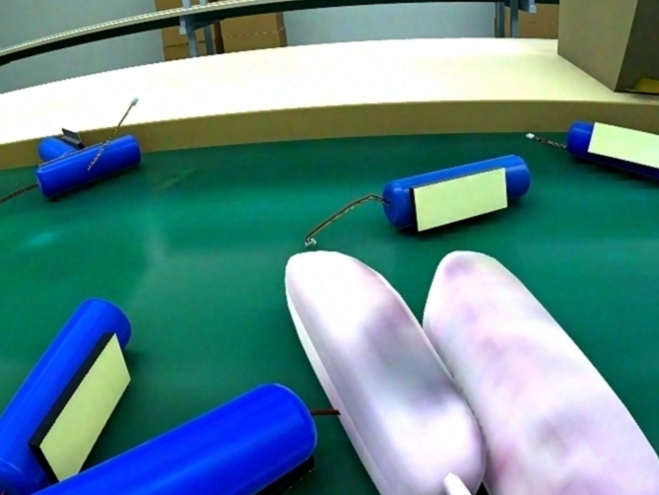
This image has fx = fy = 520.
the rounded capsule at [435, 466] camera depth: 8.8 centimetres
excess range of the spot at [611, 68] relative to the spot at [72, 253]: 10.2 centimetres
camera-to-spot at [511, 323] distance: 10.3 centimetres
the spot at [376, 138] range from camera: 32.0 centimetres
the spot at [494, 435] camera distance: 9.3 centimetres
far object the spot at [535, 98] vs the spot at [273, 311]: the spot at [535, 98]
